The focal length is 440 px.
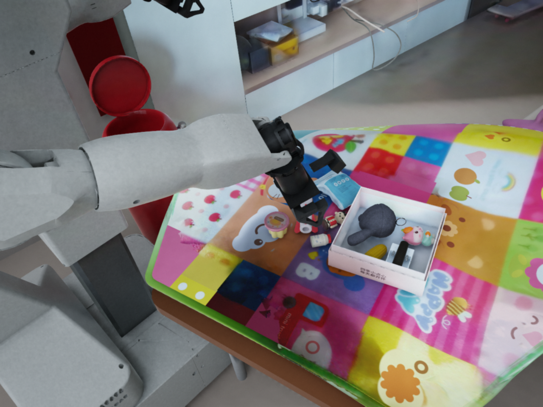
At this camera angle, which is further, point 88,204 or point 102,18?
point 102,18

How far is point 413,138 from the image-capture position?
120.9 cm

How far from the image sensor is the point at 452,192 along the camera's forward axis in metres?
1.073

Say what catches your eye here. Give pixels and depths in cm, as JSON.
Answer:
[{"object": "small white bottle", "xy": [316, 242], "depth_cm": 97.2}, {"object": "dark grey plush keyring", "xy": [382, 223], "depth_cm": 93.7}, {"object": "pale pink box", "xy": [358, 265], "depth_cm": 90.3}]

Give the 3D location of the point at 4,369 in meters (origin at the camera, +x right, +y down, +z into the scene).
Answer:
(-0.562, 0.350, 0.921)

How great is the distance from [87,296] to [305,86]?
4.961ft

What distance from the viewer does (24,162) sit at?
1.817ft

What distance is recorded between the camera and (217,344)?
88.3cm

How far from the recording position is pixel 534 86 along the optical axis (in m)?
2.265

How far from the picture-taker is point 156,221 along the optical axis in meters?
1.481

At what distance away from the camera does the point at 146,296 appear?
1.176 m

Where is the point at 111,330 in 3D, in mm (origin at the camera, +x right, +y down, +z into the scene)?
(-439, 349, 1201)

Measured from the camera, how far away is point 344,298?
2.915 feet

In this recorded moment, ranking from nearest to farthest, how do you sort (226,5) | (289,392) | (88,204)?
1. (88,204)
2. (289,392)
3. (226,5)

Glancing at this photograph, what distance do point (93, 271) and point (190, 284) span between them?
0.784ft

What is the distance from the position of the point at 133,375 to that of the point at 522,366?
809mm

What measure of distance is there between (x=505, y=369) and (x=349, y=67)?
194.7 centimetres

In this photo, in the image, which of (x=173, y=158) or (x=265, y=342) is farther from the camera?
(x=265, y=342)
